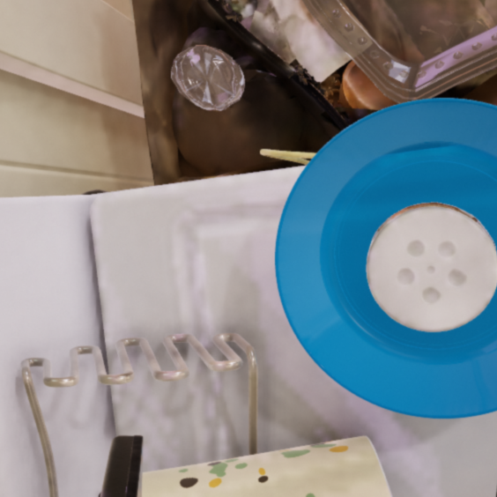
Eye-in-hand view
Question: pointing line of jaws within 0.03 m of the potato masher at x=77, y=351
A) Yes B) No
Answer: B

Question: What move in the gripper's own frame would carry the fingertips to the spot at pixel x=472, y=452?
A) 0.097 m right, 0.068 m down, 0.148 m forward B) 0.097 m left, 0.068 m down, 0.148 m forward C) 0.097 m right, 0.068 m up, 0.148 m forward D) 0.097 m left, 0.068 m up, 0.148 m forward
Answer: A

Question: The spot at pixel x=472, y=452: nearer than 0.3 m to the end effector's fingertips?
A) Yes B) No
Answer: A

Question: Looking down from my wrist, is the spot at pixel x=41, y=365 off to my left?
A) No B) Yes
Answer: B

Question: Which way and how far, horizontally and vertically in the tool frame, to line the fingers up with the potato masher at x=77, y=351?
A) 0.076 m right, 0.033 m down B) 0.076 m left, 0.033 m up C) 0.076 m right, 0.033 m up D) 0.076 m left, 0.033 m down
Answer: D

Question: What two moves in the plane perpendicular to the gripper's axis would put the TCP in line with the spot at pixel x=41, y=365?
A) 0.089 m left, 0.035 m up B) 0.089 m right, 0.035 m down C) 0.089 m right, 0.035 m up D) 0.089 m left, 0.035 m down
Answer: D

